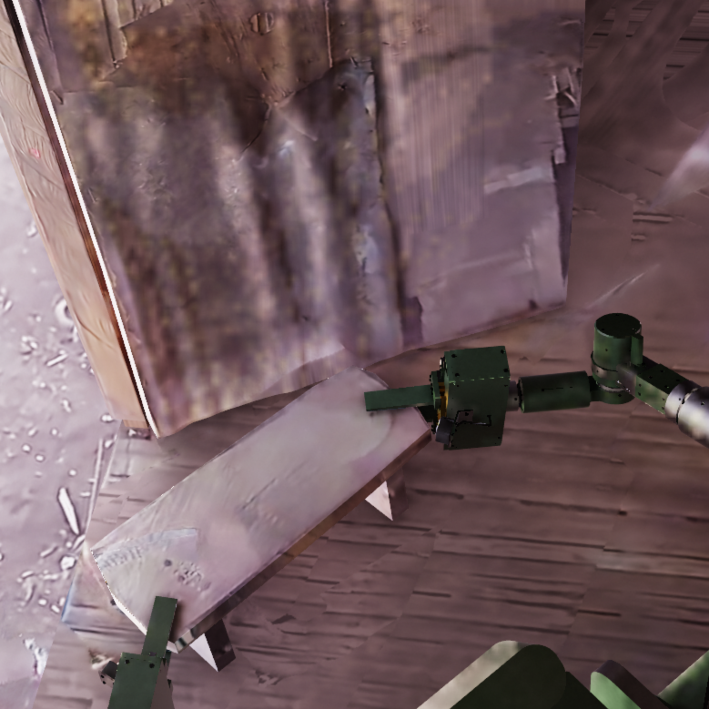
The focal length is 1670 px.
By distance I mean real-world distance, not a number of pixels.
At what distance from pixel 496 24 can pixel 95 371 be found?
0.69 m

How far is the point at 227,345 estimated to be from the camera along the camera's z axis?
2047 mm

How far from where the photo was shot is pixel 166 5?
163.2cm

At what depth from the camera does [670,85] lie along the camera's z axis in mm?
2469

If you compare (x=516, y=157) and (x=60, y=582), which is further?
(x=60, y=582)

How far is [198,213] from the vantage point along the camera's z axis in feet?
6.11

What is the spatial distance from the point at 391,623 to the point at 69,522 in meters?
0.90

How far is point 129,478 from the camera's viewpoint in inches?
83.96

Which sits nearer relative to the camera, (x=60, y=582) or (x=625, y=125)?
(x=625, y=125)

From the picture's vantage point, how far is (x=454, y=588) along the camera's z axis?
6.540ft

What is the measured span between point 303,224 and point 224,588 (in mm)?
426

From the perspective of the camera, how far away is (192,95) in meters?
1.72

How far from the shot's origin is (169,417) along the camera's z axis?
2.10 metres

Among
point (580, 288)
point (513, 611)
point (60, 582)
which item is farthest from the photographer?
point (60, 582)

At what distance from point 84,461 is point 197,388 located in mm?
759

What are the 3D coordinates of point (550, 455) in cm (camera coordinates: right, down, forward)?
(24.5, 12.6, 209.6)

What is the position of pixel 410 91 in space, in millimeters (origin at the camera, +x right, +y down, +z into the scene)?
(61, -284, 1813)
